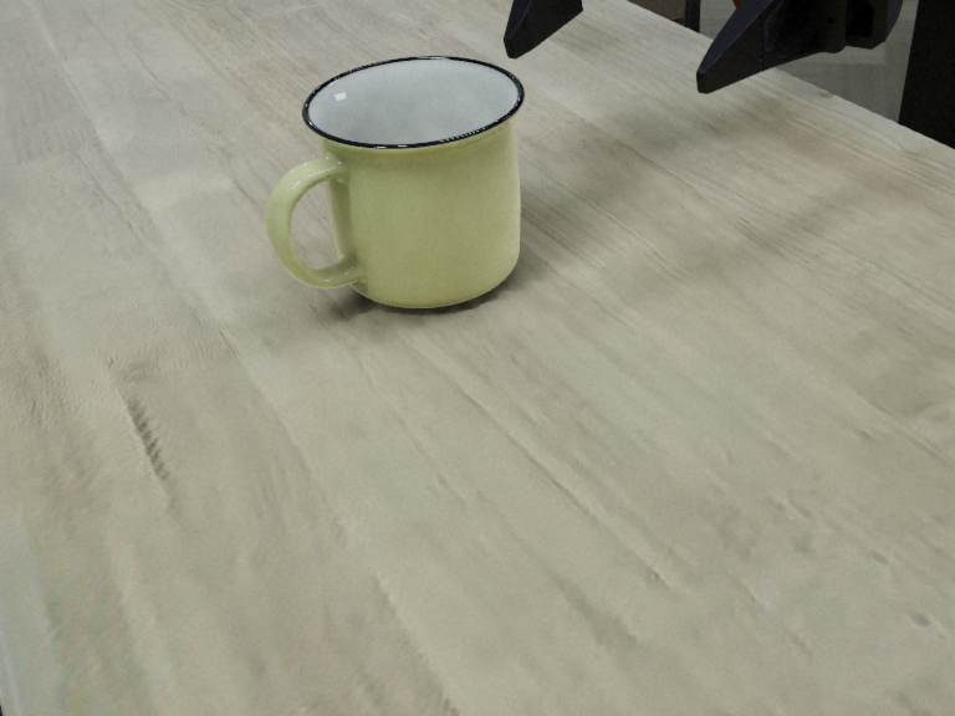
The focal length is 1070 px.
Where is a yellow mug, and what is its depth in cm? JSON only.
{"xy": [443, 142], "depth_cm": 42.6}
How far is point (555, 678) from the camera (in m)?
0.32
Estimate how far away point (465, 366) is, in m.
0.45
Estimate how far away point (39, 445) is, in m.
0.43
